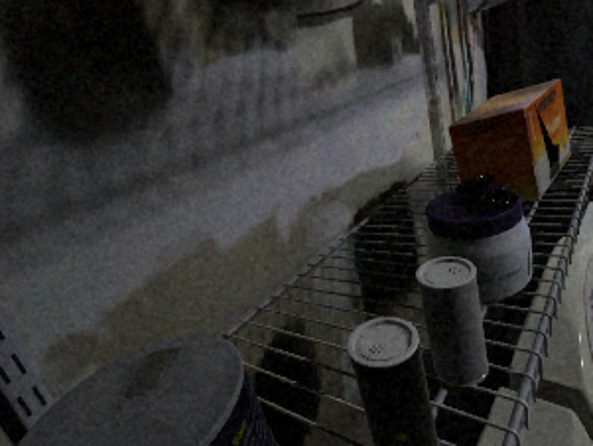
(1) Depth to the salt shaker at x=452, y=322, please. Use centimetres. A rough figure will do.
Solution: 26
(2) How far is the pepper shaker at x=396, y=370 from the surface at x=48, y=172? Use centimetres. A rough figure will do.
Solution: 31
(3) If you measured from the camera, would the surface at x=109, y=24 or the orange box at x=513, y=139 be closer?
Solution: surface at x=109, y=24
